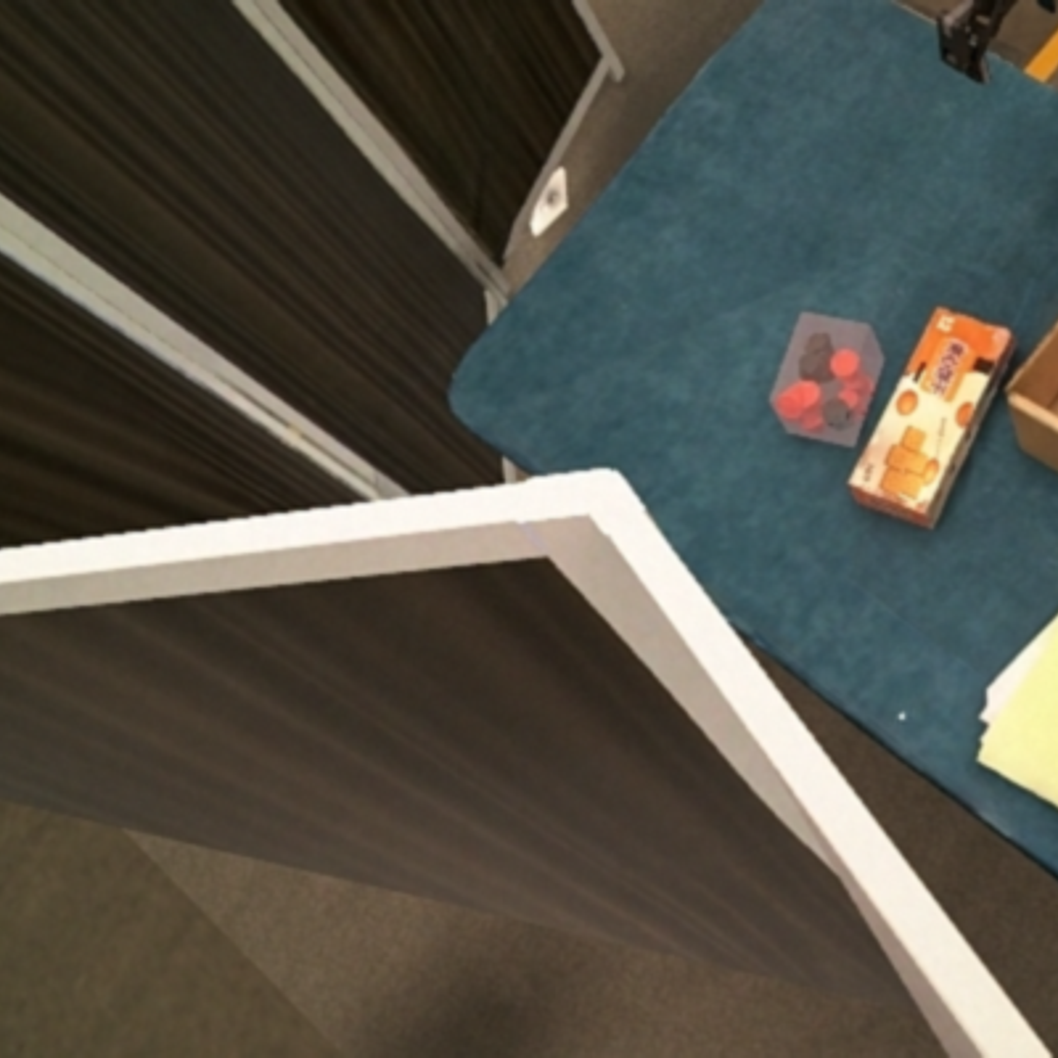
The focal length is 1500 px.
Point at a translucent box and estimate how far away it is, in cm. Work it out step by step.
Pixel: (829, 376)
Endpoints: (807, 435), (848, 320)
Size in the image = √((848 − 807)² + (435 − 320)²) = 122 px
Physical size ≈ 13.1 cm
Distance from the camera = focal length × physical size / size in the image = 1500 × 13.1 / 122 = 161.1 cm
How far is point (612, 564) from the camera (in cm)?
56.6
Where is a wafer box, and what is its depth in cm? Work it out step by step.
Pixel: (892, 474)
Endpoints: (887, 512), (975, 320)
Size in the image = √((975 − 887)² + (512 − 320)²) = 211 px
Physical size ≈ 22.3 cm
Distance from the camera = focal length × physical size / size in the image = 1500 × 22.3 / 211 = 158.5 cm
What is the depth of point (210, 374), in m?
1.643
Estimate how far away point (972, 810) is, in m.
1.455
